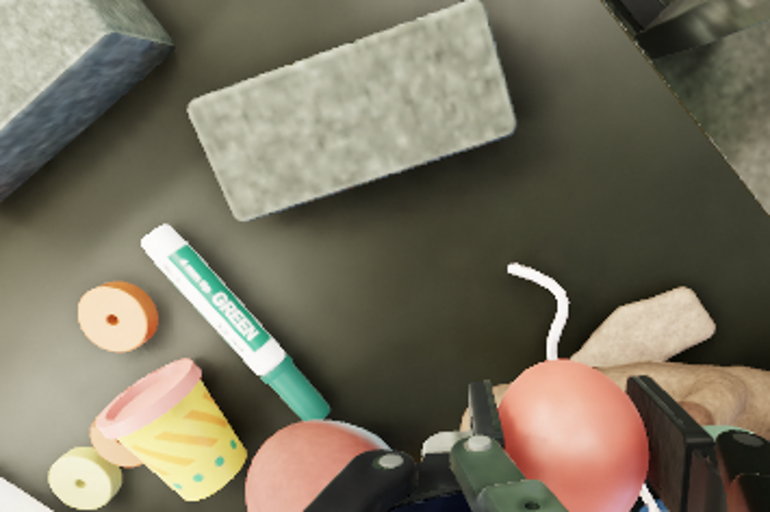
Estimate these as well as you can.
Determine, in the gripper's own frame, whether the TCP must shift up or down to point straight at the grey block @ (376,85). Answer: up
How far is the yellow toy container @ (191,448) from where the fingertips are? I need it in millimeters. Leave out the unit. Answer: 197
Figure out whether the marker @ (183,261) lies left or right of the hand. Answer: left
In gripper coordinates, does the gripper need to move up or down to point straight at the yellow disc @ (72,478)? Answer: down
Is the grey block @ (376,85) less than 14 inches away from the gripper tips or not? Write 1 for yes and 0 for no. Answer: 1
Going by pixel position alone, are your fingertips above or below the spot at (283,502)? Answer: above
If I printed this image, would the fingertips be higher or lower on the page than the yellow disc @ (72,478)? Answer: higher
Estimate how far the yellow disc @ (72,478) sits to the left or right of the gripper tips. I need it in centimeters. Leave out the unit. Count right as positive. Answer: -24.0
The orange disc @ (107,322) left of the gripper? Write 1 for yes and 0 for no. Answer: 1
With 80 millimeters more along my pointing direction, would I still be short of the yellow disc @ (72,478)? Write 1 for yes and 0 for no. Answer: 1
